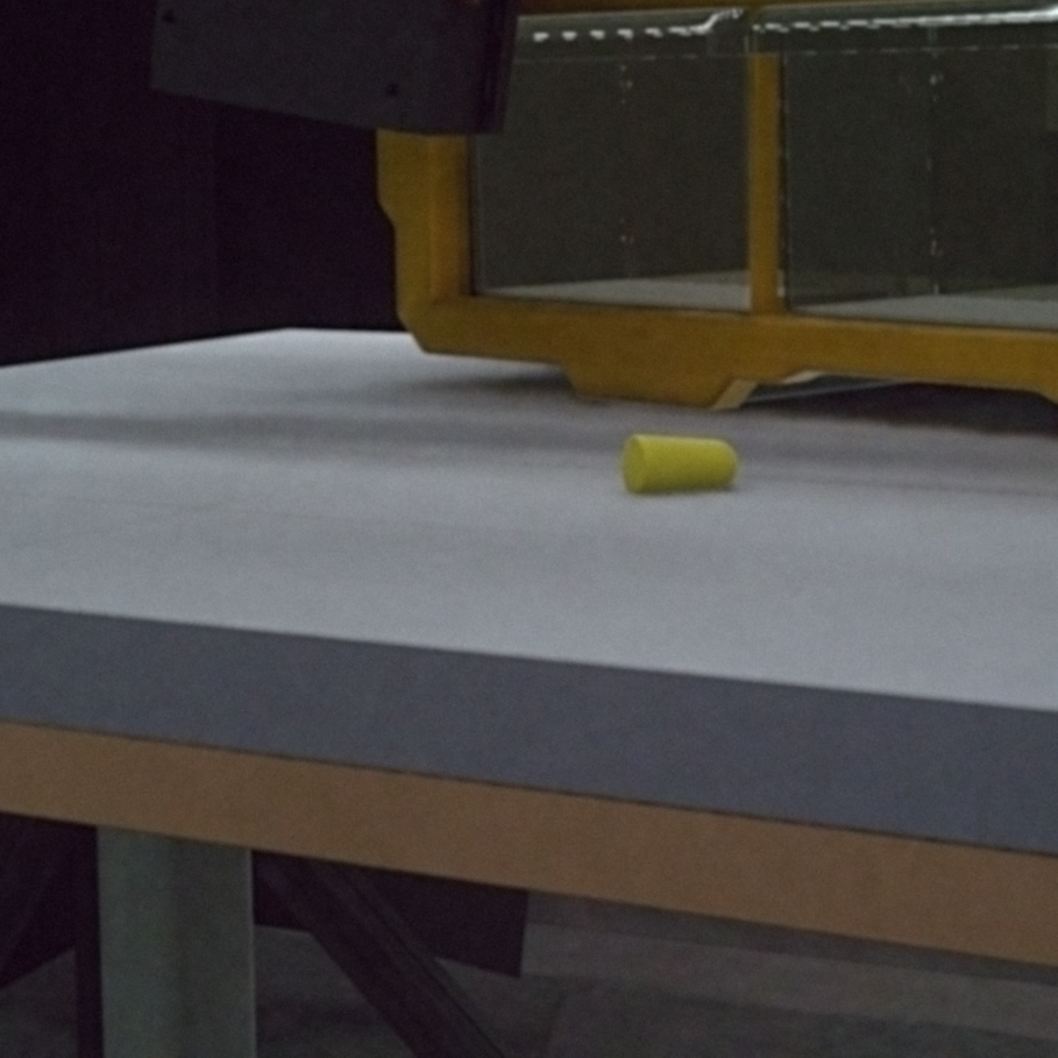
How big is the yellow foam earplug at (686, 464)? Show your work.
Physical span ≈ 2.5 cm
Edges: (621, 464), (737, 464)
Span in pixels = 737 - 621 = 116 px
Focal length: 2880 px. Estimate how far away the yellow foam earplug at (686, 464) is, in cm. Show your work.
Depth = focal length · physical span / span in pixels = 2880 · 2.5 / 116 = 62.1 cm
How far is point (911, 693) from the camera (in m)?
0.407
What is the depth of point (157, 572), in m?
0.521
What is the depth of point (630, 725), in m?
0.431
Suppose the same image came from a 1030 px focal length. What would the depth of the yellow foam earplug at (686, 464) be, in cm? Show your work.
Depth = focal length · physical span / span in pixels = 1030 · 2.5 / 116 = 22.2 cm
